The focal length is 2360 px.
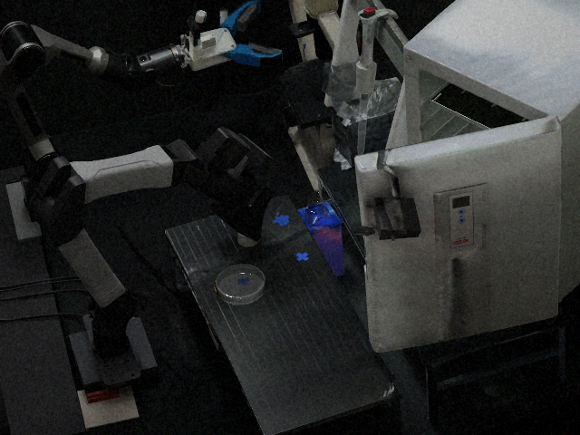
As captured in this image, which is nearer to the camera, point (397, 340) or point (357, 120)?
point (397, 340)

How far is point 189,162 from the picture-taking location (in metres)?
4.204

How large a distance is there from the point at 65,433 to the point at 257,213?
536mm

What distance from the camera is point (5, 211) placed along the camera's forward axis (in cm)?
485.0

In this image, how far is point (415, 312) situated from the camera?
4.093 meters

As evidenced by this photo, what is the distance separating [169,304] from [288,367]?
45.0 cm

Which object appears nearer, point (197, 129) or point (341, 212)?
point (341, 212)

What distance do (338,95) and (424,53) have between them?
490mm

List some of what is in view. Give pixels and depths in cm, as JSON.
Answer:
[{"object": "white pipette", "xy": [374, 15], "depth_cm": 429.6}, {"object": "petri dish", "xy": [253, 282], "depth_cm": 432.1}]

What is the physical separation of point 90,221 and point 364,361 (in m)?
0.823

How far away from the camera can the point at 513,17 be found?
13.497 feet

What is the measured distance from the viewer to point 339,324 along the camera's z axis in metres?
4.251

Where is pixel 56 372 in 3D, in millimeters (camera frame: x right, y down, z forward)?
(-439, 292, 4442)

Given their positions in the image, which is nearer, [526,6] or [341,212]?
[526,6]

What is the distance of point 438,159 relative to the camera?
152.30 inches

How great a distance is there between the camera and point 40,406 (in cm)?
437.9

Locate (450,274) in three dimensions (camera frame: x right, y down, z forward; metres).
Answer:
(0.275, 0.097, 4.041)

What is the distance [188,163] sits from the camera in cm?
420.5
